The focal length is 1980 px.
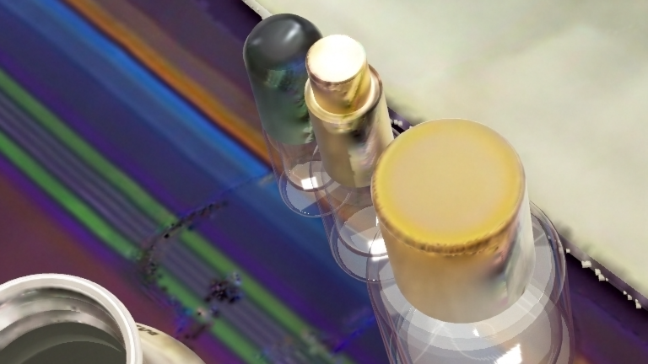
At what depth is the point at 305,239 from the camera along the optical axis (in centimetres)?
50.4

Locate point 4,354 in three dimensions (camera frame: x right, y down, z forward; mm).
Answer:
(-55, 30, 340)

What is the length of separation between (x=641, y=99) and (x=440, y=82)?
0.05 meters

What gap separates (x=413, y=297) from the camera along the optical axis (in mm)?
430

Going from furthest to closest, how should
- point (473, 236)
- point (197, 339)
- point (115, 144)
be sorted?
point (115, 144)
point (197, 339)
point (473, 236)

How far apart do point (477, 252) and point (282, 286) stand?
0.336 ft

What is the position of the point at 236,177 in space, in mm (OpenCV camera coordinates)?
(-23, -1, 516)

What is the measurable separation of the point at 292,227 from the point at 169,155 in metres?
0.04

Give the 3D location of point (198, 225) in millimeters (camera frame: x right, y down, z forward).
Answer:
(-32, 11, 510)

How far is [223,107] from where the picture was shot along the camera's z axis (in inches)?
20.78

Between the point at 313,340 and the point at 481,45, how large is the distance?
9.1 cm

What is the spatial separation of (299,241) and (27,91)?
0.09 m

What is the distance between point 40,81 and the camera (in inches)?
21.25

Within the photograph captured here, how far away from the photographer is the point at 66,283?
32.8cm

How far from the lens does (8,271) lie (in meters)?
0.51

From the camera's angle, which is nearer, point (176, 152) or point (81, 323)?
point (81, 323)

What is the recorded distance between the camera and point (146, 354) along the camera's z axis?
1.132ft

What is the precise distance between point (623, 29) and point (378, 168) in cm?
12.6

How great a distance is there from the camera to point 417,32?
0.52m

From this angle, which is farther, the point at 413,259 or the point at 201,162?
the point at 201,162

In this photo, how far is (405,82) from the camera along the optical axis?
20.27 inches

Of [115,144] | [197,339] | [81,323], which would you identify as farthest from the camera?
[115,144]
